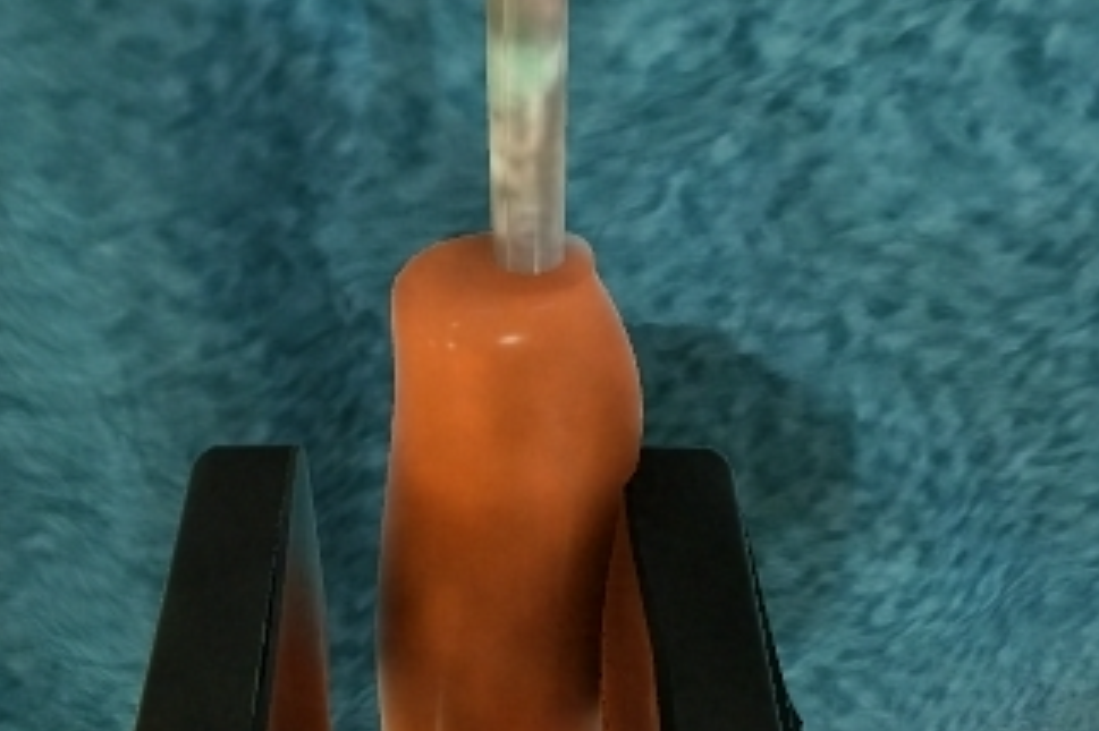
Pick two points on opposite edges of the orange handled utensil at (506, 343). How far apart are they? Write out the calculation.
True size ~ 1.3 cm
Endpoints: (394, 337), (632, 350)
Apparent size = sqrt((632 - 394)**2 + (350 - 337)**2) = 238 px
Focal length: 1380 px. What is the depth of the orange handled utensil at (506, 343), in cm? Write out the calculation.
Distance from the camera = focal length * true size / apparent size = 1380 * 1.3 / 238 = 7.5 cm
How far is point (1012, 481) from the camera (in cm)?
11.9
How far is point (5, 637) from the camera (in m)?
0.14
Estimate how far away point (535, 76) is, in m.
0.07
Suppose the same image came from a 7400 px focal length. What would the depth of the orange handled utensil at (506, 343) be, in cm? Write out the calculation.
Distance from the camera = focal length * true size / apparent size = 7400 * 1.3 / 238 = 40.4 cm
